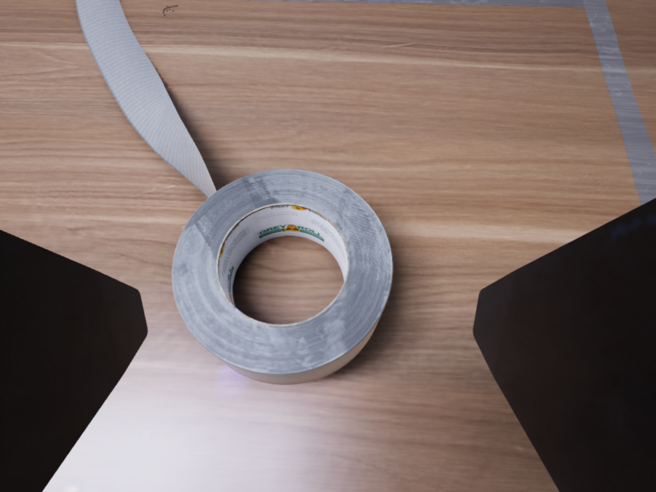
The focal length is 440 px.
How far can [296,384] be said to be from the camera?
11.13 inches

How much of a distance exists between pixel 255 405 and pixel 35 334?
0.235 meters

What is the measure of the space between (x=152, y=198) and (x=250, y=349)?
0.163 m

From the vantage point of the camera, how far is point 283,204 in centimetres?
28.3

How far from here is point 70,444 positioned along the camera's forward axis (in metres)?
0.071

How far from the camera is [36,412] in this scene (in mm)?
63

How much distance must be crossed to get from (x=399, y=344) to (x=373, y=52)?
26.9 cm

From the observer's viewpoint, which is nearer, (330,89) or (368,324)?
(368,324)

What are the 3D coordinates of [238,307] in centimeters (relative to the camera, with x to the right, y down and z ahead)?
(-6.2, 4.3, 30.5)

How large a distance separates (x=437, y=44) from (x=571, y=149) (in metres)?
0.154

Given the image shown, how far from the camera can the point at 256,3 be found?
429 millimetres

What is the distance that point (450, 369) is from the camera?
290 mm

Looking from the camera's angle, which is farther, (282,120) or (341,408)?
(282,120)

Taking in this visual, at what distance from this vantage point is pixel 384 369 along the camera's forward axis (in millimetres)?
289

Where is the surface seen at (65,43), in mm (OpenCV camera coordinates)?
(-242, -187, 405)

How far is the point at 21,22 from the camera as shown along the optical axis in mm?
416

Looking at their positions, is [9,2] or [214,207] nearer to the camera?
[214,207]

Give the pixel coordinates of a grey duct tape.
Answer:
[281,213]
